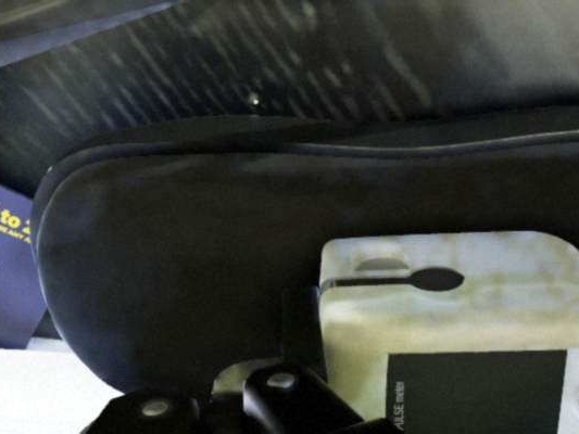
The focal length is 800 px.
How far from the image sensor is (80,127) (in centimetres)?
20.0

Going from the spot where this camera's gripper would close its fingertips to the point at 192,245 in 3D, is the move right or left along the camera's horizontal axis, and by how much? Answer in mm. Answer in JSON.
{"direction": "left", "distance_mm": 55}

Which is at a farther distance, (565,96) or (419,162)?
(565,96)

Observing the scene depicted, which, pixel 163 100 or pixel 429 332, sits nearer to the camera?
pixel 429 332

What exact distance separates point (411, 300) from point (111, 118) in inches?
3.75

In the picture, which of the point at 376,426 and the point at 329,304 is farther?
the point at 329,304

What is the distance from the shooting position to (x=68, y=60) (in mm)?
191

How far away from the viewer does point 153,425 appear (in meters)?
0.111

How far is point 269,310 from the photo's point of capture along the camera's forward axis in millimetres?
171

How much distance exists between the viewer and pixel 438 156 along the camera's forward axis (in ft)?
0.585

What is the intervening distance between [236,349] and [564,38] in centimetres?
10.6

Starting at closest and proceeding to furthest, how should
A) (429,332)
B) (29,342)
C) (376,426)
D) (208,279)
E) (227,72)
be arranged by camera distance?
(376,426) < (429,332) < (208,279) < (227,72) < (29,342)

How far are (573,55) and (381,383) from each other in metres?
0.101

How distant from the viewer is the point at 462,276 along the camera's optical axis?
0.490ft

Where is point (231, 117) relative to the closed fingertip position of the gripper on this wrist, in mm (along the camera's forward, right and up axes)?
(14, -49, 43)

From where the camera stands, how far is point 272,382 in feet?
0.391

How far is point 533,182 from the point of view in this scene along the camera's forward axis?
0.545 feet

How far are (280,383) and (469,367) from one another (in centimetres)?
3.9

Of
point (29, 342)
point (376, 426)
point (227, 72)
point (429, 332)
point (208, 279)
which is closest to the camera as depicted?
point (376, 426)

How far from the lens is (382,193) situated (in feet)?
0.547

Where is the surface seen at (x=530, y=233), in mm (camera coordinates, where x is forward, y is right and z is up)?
(164, 49, -3)

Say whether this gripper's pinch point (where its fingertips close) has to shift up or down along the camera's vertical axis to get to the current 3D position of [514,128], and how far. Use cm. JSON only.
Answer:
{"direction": "up", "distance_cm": 4.0}

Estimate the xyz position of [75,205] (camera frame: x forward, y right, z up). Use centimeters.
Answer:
(16.5, -4.4, 0.2)

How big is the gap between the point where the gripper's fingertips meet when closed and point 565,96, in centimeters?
6.7

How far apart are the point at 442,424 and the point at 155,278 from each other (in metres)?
0.065

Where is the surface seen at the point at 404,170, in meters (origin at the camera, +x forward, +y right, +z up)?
(0.174, 0.025, 0.010)

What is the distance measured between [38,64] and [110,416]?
107mm
